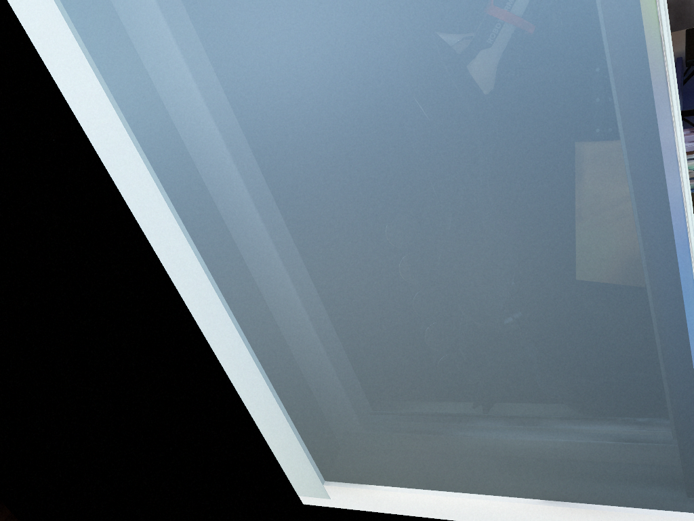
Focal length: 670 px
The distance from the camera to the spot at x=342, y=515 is 1.06 m.
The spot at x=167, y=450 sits 1.21 m from the camera.
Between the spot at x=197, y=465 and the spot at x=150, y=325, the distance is 0.33 m.
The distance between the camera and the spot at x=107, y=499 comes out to 1.43 m.
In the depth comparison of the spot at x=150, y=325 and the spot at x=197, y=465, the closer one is the spot at x=150, y=325.
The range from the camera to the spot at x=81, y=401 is 1.22 m.
